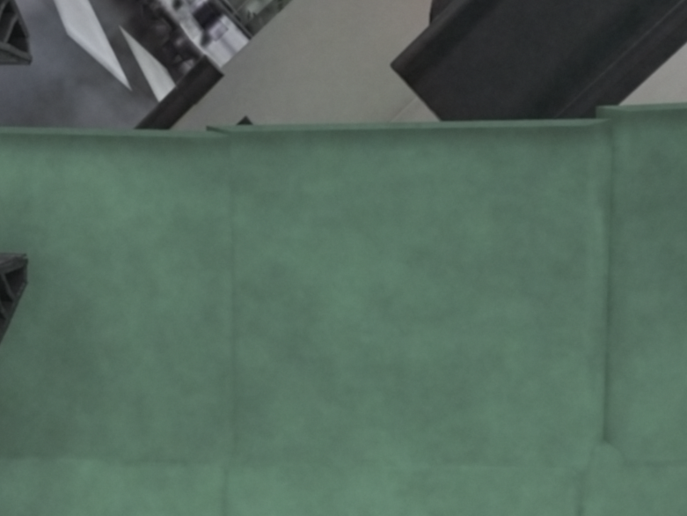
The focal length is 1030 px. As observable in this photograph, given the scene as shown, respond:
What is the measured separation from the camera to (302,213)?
215 millimetres

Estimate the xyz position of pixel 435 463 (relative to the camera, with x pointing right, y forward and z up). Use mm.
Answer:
(20, 220, -44)

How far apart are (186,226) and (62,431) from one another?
2.17 inches

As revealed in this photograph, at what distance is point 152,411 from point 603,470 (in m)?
0.098

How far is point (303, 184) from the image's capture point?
0.701 ft

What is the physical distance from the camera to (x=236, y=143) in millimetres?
214

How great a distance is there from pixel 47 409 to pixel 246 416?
0.148ft

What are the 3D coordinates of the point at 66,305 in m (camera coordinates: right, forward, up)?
(-0.060, 0.225, -0.010)

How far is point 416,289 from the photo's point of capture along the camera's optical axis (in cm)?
21.4

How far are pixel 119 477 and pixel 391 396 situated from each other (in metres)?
0.064

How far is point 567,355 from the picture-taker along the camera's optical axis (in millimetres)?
212

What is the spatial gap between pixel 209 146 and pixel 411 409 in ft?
0.228

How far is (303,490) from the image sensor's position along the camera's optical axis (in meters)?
0.224

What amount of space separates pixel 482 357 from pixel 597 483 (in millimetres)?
36

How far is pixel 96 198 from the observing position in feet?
0.722

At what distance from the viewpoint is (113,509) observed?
0.230 meters

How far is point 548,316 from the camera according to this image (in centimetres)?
21.1

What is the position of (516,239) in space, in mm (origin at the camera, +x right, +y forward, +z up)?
(35, 210, 4)
